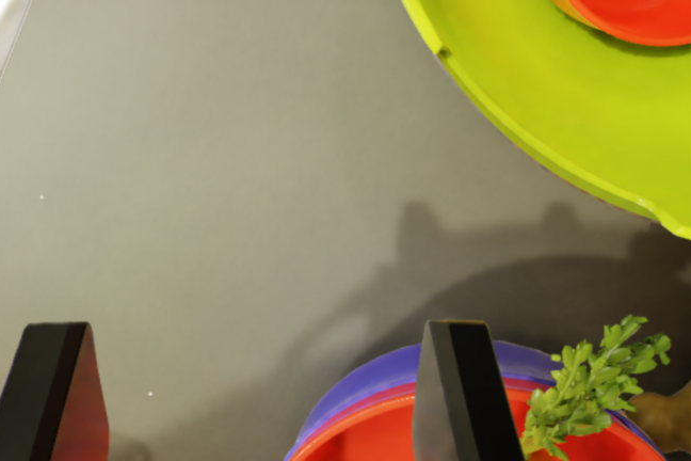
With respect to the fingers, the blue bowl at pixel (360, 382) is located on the right.
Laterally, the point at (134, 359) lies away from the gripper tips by 5.3 cm left.
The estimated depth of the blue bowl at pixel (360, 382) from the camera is 28.3 cm.
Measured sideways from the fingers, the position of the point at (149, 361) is 4.8 cm left.
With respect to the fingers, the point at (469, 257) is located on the right.
